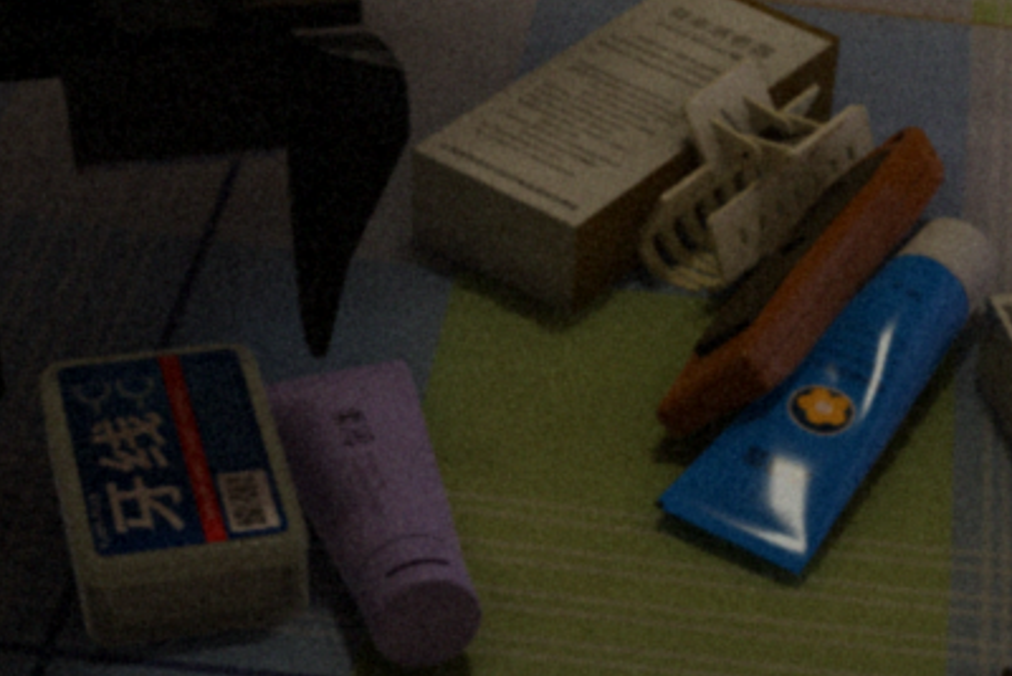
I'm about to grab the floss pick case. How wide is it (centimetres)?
5.7 cm
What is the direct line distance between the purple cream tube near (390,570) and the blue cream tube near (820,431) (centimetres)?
14.0 cm
